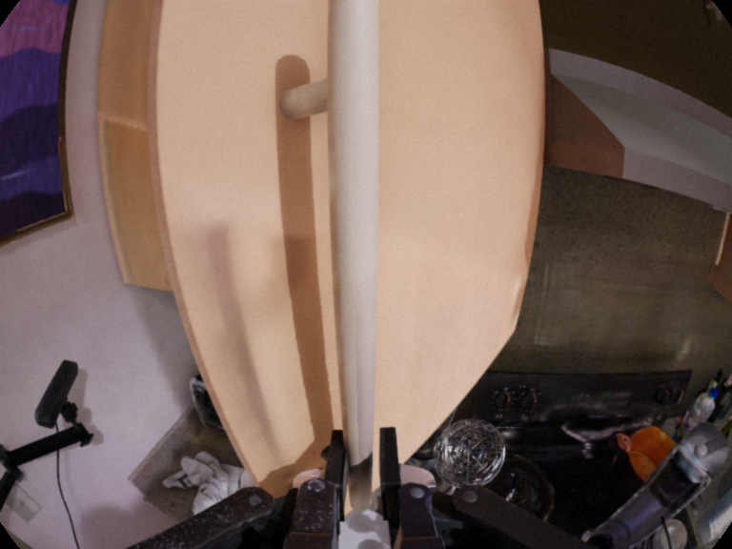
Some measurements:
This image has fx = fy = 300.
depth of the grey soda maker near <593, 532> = 39.7 centimeters
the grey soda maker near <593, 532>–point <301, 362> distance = 87.9 centimeters
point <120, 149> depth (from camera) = 45.1 centimeters
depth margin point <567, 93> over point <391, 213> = 11.8 centimeters
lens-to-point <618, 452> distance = 50.3 centimeters
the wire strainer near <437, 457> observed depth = 55.2 centimeters
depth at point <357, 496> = 12.2 centimeters
